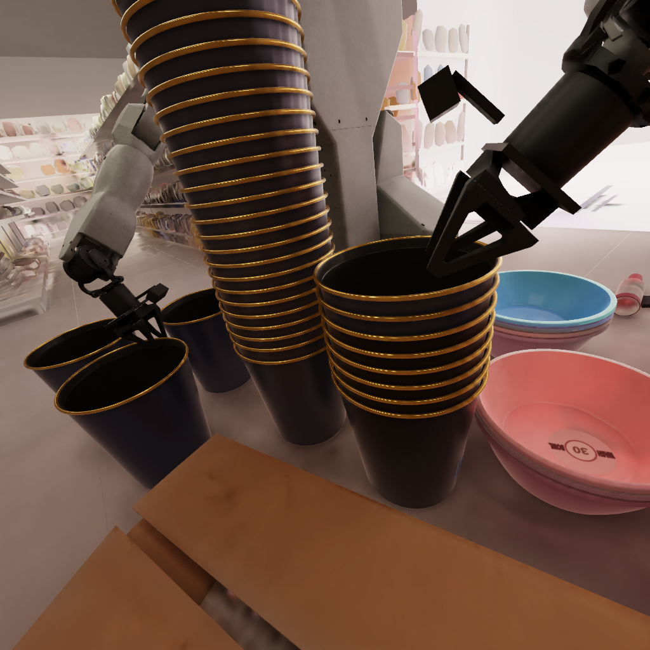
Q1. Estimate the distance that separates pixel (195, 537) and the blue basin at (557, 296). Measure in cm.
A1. 104.7 cm

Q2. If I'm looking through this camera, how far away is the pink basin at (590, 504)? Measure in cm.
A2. 44.0 cm

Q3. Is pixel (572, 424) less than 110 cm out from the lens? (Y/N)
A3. Y

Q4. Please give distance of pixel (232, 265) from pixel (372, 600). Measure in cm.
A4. 45.3 cm

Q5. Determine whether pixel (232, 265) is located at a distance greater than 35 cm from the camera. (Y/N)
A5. Y

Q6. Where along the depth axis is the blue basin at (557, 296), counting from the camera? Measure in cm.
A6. 90.2 cm

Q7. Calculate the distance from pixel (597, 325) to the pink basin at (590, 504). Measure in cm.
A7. 43.5 cm

